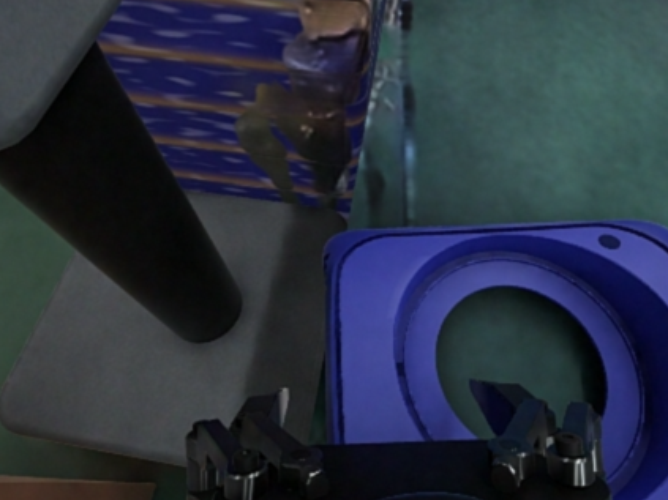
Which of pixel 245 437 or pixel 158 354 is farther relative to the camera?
pixel 158 354

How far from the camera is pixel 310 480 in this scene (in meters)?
0.11

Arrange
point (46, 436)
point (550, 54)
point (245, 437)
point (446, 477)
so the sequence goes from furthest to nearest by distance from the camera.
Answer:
point (46, 436), point (550, 54), point (245, 437), point (446, 477)

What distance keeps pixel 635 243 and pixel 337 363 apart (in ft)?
0.58

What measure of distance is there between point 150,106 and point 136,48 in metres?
0.13

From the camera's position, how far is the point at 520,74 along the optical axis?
36.8 cm

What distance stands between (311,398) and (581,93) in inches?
22.72

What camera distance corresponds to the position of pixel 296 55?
641 mm

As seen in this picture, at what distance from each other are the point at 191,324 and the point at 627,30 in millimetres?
652

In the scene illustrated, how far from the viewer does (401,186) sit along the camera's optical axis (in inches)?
12.67

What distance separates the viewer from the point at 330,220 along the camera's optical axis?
876 mm

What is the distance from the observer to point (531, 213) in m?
0.31

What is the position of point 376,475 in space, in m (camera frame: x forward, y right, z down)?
(0.118, 0.011, 0.055)

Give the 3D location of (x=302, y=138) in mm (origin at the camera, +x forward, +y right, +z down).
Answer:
(803, -56, -210)

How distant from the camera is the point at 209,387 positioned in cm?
75.0

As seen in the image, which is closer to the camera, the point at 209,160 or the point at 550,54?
the point at 550,54

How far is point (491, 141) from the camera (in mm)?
337

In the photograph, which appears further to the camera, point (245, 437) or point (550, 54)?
point (550, 54)

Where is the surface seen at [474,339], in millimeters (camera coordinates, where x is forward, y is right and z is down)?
(272, 85, 52)

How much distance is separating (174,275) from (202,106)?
35.3 cm

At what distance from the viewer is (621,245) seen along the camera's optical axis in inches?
9.58

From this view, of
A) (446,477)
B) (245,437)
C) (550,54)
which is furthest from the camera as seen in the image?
(550,54)

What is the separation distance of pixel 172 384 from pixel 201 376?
4.5cm
